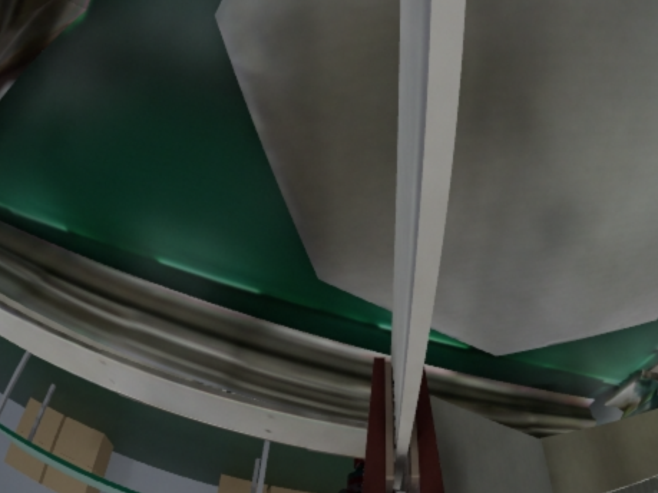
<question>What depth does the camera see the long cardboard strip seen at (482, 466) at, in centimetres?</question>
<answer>From where the picture was taken, the long cardboard strip seen at (482, 466) is about 13.9 cm away.</answer>
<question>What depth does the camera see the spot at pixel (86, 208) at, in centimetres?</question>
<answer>From where the picture was taken, the spot at pixel (86, 208) is about 18.9 cm away.</answer>
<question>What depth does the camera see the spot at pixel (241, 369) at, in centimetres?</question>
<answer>From where the picture was taken, the spot at pixel (241, 369) is about 20.0 cm away.</answer>
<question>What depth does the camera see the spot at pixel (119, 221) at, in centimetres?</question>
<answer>From where the picture was taken, the spot at pixel (119, 221) is about 19.3 cm away.</answer>
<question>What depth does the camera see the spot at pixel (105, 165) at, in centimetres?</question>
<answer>From where the picture was taken, the spot at pixel (105, 165) is about 17.0 cm away.</answer>
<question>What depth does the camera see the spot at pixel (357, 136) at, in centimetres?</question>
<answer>From where the picture was taken, the spot at pixel (357, 136) is about 14.7 cm away.</answer>
